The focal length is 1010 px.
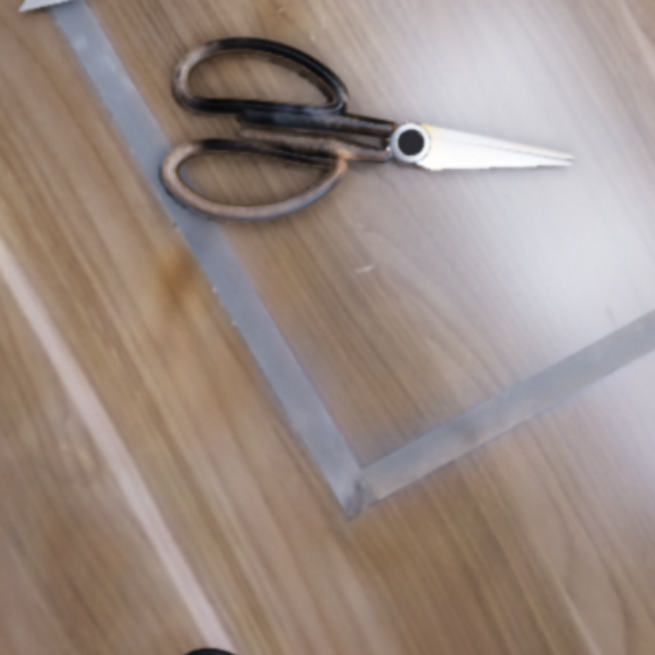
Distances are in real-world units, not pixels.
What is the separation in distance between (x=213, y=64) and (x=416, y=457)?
231mm

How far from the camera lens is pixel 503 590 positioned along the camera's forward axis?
0.539m

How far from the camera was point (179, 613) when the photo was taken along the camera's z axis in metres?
0.540

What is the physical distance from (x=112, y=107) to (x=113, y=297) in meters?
0.100

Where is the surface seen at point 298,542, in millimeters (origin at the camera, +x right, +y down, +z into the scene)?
(-15, 111, 537)

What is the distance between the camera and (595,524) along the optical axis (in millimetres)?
537

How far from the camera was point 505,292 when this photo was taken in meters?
0.529

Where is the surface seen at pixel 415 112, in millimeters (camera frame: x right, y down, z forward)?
(46, -112, 523)

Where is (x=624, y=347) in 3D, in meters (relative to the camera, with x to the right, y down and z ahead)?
(0.152, 0.010, 0.531)

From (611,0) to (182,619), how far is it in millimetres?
391

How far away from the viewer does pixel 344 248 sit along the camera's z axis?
52.8cm

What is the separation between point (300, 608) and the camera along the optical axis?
540 mm

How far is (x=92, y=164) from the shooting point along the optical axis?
0.525m

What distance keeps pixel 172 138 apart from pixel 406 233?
13.3cm

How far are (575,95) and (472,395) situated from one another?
0.537 ft

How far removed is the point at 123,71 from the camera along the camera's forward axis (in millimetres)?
521

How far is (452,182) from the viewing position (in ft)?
1.724

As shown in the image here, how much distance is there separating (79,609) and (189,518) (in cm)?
7.6
